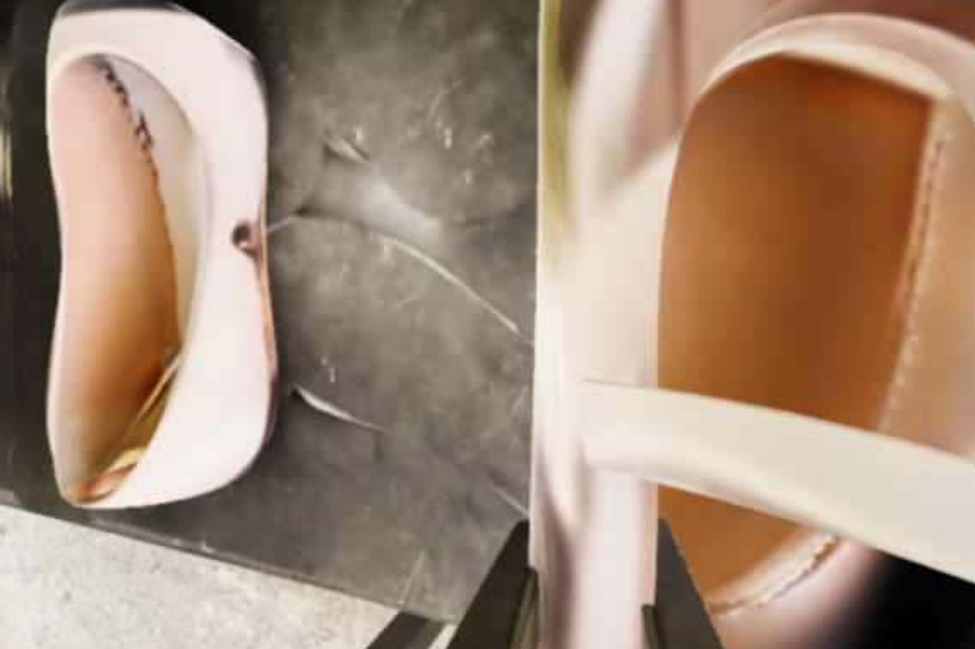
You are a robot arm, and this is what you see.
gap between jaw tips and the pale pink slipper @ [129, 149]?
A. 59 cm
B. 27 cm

B

